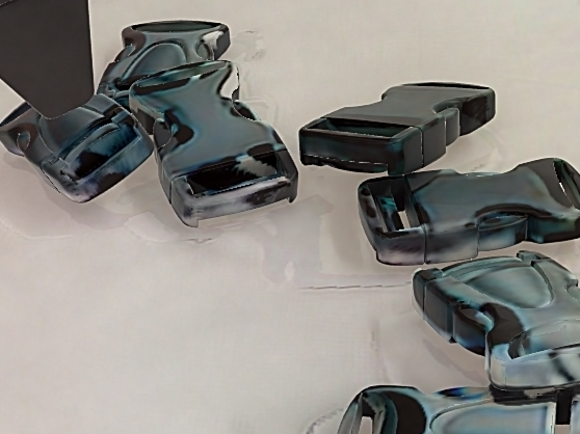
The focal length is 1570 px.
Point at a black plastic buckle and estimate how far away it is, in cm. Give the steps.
Location: (94, 155)
Endpoints: (39, 175), (113, 100)
Size in pixels = sqrt((113 - 39)^2 + (175 - 100)^2) = 105 px
Real size: about 2.3 cm
Distance = focal length * real size / size in pixels = 1570 * 2.3 / 105 = 34.4 cm
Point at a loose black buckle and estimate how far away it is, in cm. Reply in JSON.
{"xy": [462, 224], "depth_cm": 31.9}
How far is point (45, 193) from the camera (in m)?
0.36
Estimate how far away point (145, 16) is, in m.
0.43
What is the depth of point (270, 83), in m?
0.39
